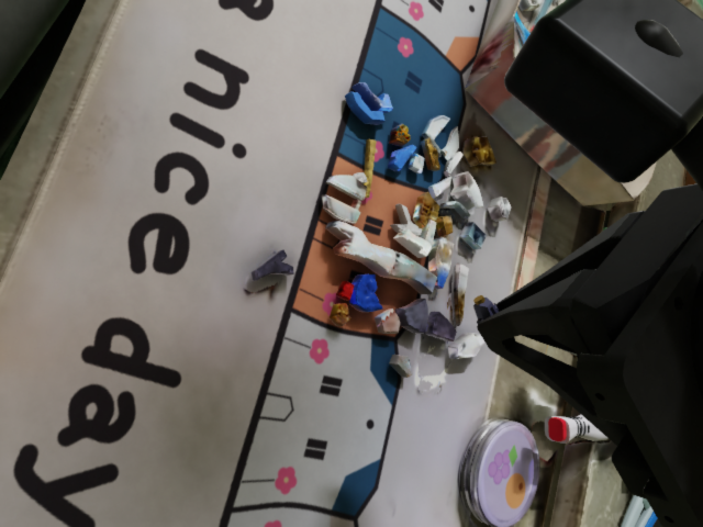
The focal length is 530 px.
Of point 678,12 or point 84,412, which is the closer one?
point 678,12

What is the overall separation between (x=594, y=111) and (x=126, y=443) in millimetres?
221

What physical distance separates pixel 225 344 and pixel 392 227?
0.12 meters

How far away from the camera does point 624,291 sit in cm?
15.4

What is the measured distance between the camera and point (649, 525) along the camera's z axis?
0.38 m

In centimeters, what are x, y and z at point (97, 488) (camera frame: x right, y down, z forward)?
(-10.8, 9.5, 22.5)

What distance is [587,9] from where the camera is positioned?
0.404 feet

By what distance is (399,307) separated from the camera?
0.32 metres

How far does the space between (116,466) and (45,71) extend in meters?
0.27

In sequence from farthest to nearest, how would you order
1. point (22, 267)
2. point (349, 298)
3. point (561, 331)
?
point (349, 298) → point (22, 267) → point (561, 331)

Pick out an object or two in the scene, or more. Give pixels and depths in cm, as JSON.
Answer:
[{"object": "white angular chunk", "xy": [466, 350], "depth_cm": 33.4}, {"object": "yellow-tan bar", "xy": [369, 152], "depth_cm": 30.8}, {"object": "white angular block", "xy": [419, 247], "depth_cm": 31.7}, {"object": "round purple container", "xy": [501, 456], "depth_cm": 34.2}, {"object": "white wedge-like block", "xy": [332, 203], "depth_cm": 28.9}]

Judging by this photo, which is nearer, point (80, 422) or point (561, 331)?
point (561, 331)

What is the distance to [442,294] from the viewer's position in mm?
339

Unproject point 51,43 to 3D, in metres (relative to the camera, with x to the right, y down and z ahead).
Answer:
(-0.199, -0.146, 0.351)

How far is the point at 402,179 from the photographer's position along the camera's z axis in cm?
32.6

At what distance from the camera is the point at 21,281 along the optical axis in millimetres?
214

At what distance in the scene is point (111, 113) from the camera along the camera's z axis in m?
0.24

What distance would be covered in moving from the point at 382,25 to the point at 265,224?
0.15m
